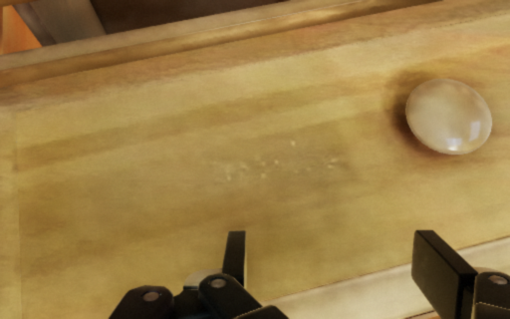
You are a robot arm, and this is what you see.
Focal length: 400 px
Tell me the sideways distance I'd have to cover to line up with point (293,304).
Left by 1.1 centimeters.
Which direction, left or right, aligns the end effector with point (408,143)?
Right.
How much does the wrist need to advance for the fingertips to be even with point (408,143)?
7.2 centimeters.
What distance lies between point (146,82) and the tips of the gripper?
15.1 centimeters.
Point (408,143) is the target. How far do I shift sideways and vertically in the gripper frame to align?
Right by 5.9 centimeters, up by 3.0 centimeters.
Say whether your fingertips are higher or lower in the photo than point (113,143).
Lower.
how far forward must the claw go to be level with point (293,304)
2.3 centimeters.
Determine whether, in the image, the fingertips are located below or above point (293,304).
Above.
